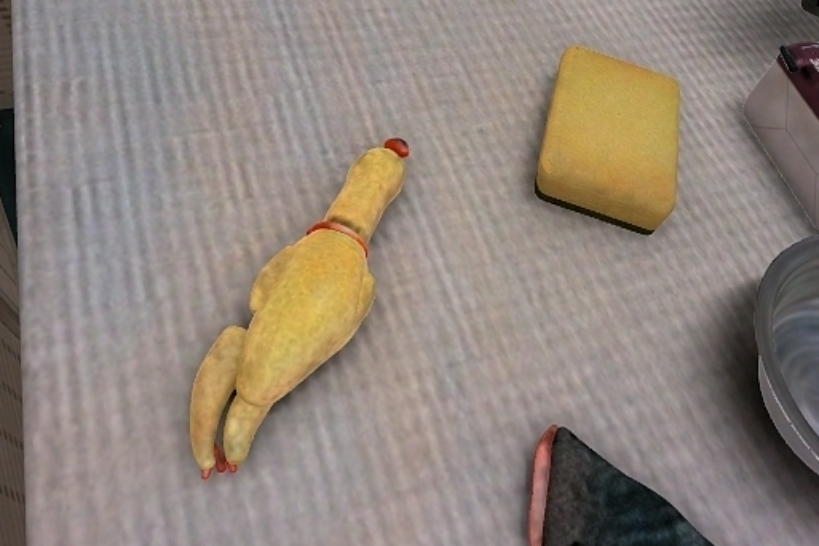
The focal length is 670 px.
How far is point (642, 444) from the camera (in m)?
0.28
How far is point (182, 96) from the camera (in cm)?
34.0
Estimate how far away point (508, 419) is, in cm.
27.9
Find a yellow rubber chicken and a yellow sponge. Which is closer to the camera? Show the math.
Yellow rubber chicken: at (283, 345), depth: about 24.9 cm
Yellow sponge: at (626, 149), depth: about 33.8 cm
Compare the depths: 24.9 < 33.8
Closer to the camera: yellow rubber chicken
